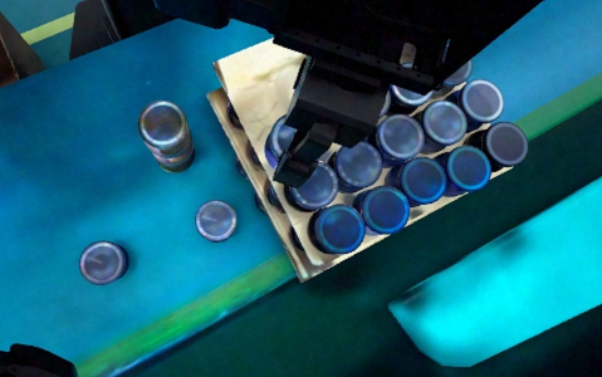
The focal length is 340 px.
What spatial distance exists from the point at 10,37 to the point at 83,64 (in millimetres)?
643

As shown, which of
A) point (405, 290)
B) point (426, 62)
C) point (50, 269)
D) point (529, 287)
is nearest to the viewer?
point (426, 62)

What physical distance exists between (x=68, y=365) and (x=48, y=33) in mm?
1352

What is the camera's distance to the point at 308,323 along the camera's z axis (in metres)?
0.539

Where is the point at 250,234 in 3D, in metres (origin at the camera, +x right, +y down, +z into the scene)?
(-0.085, 0.074, 0.530)

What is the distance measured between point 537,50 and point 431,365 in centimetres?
60.1

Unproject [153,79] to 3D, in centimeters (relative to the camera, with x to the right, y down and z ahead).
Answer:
(-24.6, -17.7, 53.6)

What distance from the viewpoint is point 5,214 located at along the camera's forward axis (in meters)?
0.436

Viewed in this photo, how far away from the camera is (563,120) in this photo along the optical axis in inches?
28.65

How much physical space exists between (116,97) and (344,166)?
37.6 cm

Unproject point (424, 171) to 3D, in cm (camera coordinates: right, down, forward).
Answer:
(14.7, -1.9, 47.0)

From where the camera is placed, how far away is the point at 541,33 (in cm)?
75.2

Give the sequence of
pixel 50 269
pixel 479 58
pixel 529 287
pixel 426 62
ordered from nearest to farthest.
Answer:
pixel 426 62 → pixel 50 269 → pixel 529 287 → pixel 479 58

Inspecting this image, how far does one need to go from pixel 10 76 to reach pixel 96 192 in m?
1.019

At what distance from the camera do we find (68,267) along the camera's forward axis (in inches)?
17.57

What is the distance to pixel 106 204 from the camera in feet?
1.569

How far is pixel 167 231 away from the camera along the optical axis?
496mm

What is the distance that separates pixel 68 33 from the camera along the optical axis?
1.162m

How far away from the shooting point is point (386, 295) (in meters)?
0.583

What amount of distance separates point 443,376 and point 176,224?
1.606 ft

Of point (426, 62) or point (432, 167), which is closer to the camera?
point (426, 62)

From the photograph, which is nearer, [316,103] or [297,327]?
[316,103]
